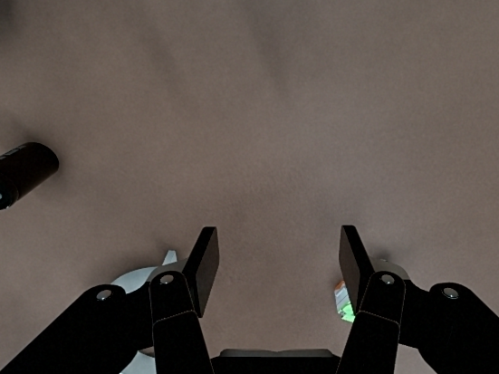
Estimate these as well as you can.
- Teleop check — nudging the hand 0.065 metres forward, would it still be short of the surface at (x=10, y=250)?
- Yes.
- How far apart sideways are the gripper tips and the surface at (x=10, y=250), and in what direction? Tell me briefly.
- From here, 0.235 metres left.
